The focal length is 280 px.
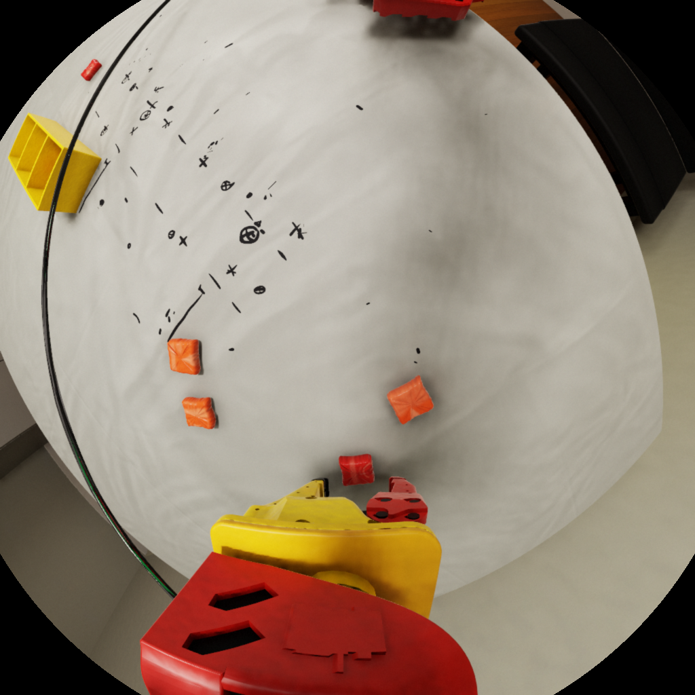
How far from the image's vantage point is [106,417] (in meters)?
0.174

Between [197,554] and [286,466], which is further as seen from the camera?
[197,554]

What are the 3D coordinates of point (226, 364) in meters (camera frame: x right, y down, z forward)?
(-0.072, 0.010, 0.155)

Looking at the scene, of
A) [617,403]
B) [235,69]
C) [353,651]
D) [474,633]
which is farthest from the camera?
[474,633]

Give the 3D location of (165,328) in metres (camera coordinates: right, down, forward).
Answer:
(-0.115, -0.012, 0.150)

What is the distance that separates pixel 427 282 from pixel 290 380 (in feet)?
0.305

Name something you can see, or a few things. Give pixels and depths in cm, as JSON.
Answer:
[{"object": "orange candy", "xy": [412, 404], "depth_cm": 14.8}]

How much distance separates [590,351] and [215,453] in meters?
0.280

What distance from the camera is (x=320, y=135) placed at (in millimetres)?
119

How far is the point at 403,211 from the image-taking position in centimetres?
13.0

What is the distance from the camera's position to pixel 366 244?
0.444 feet

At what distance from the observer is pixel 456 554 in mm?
204

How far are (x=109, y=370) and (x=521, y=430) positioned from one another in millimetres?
310

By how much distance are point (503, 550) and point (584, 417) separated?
168 millimetres

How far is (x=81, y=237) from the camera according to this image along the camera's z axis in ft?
0.434

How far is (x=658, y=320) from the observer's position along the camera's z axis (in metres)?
0.311

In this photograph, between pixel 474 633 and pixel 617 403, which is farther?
pixel 474 633

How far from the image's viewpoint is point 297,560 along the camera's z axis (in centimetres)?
6.0
